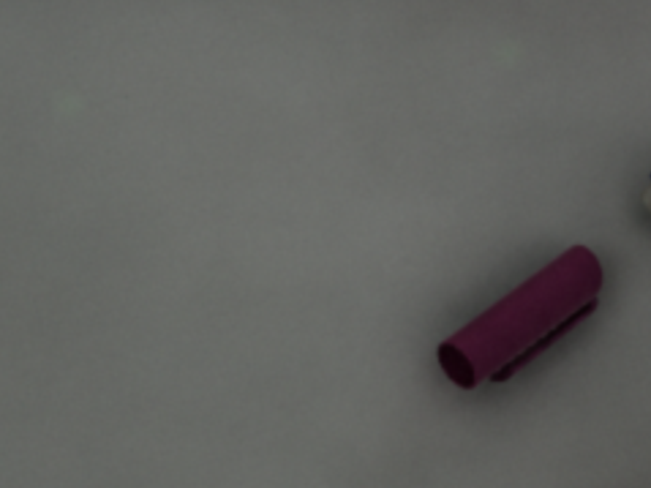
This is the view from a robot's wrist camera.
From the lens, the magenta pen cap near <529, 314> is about 20.5 cm away.
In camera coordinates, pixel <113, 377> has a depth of 18.5 cm.
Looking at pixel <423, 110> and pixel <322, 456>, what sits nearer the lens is pixel <322, 456>.
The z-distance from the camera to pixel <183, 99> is 21.4 cm.
